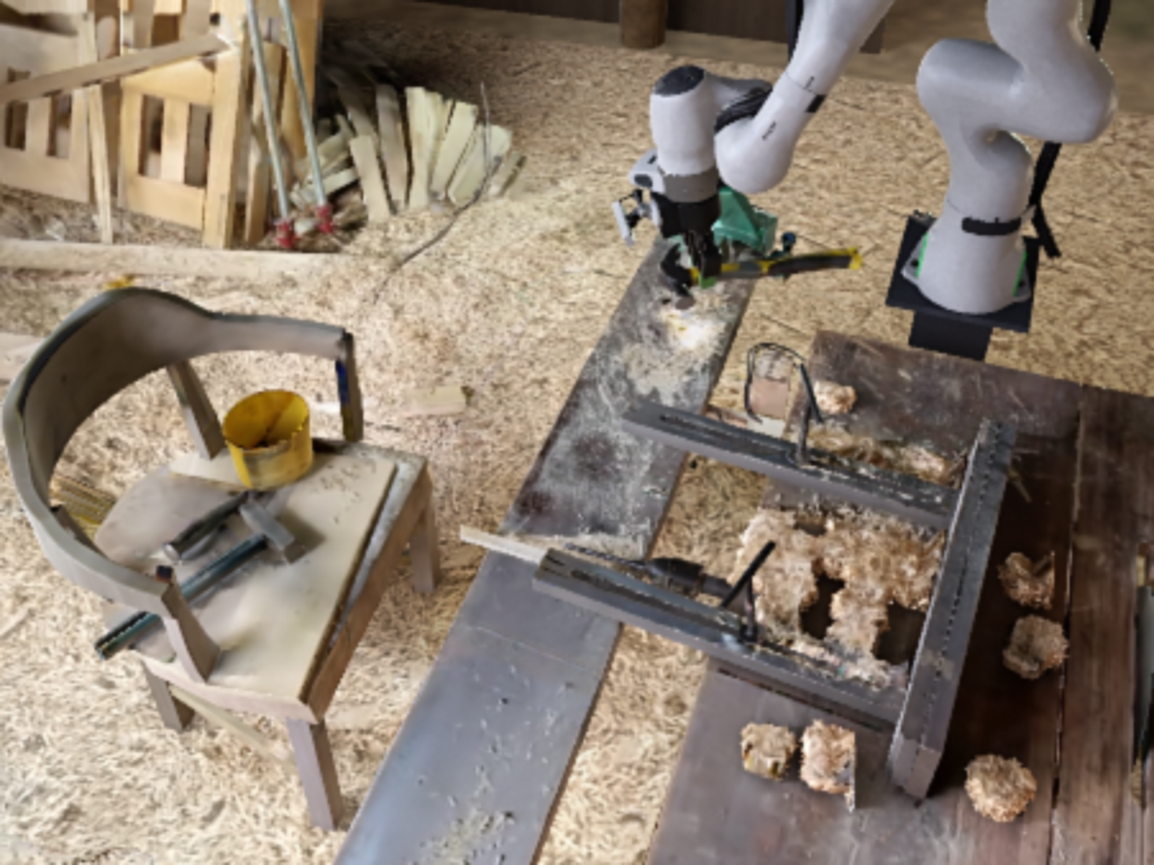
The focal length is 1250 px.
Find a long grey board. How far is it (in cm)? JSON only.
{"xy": [528, 717], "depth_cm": 152.1}
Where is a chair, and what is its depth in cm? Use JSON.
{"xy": [298, 615], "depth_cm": 187.8}
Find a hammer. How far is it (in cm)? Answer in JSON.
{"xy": [257, 541], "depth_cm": 196.1}
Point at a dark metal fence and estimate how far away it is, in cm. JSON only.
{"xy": [825, 664], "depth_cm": 141.2}
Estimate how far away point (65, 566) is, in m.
1.72
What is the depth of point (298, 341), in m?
2.07
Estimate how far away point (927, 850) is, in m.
1.26
